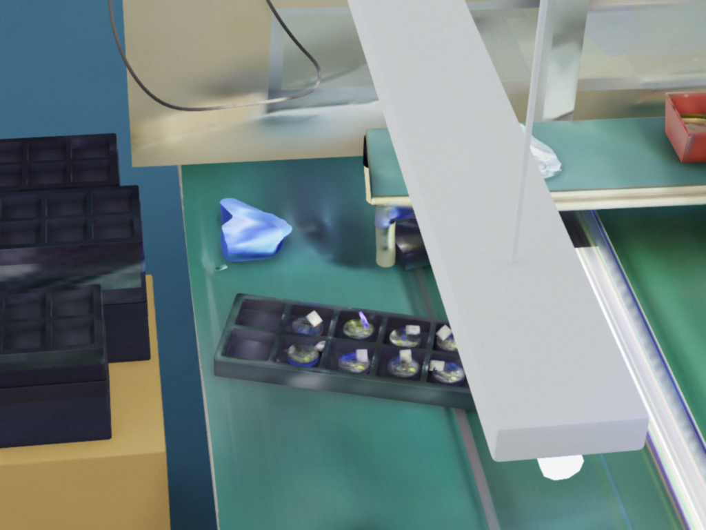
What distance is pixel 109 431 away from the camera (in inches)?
86.17

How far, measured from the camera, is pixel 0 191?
2285mm

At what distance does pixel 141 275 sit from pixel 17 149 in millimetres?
333

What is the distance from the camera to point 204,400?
1.981 meters

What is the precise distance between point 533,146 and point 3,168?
0.799 meters

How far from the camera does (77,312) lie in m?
2.182

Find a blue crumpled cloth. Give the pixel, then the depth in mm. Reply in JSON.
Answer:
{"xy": [263, 229], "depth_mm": 2182}

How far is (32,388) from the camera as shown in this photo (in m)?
2.114

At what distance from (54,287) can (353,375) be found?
19.27 inches

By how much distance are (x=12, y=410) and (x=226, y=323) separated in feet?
1.105

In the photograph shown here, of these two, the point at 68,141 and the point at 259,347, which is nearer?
the point at 259,347

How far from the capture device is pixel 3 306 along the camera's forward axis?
217.2 centimetres

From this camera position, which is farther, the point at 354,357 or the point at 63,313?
the point at 63,313

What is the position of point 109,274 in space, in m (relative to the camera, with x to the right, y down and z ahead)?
(-0.351, 0.013, 2.225)

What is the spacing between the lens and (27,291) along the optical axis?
7.173 ft

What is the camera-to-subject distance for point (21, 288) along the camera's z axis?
221.7 cm

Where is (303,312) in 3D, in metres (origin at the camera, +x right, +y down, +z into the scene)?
(-0.068, 0.064, 2.093)

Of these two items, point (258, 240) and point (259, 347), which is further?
point (258, 240)

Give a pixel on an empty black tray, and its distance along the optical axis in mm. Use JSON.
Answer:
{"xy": [43, 336], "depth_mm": 2137}
